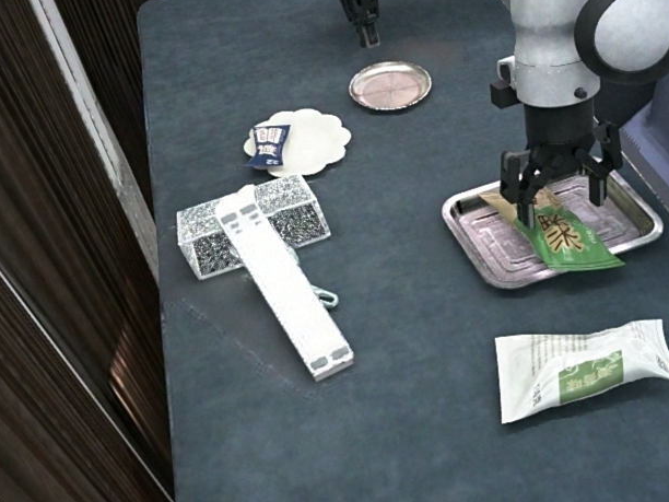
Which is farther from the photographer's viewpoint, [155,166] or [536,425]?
[155,166]

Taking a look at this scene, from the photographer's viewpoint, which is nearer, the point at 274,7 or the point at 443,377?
the point at 443,377

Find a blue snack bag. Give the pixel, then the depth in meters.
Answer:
[266, 143], 1.145 meters

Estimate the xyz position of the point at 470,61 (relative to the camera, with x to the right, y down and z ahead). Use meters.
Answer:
(0.231, -0.321, 1.280)

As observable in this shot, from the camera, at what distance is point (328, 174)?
1.125 meters

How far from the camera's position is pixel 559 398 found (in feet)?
2.590

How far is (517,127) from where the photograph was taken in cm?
114.8

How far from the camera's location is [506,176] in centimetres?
87.7

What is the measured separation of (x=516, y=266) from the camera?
959 millimetres

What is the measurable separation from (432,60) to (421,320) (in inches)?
22.15

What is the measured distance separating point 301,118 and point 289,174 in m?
0.142

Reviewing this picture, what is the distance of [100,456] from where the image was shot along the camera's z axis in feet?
2.417

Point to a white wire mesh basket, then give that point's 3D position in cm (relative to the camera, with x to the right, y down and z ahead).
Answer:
[298,178], at (-5.1, -10.3, 106.8)

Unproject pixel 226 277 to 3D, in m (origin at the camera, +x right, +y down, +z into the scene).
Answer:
(-0.145, 0.035, 1.006)

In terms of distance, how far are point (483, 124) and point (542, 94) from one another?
35.5cm

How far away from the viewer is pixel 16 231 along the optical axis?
2.735 feet

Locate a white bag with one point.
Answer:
[617,351]

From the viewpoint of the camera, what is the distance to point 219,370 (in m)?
0.903

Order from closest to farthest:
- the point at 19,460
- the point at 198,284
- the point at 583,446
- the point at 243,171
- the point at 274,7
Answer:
the point at 19,460, the point at 583,446, the point at 198,284, the point at 243,171, the point at 274,7

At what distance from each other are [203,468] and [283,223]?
0.380 metres

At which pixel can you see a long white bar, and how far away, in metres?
(278, 267), 0.920 metres

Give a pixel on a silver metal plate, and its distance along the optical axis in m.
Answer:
(376, 81), 1.272 m
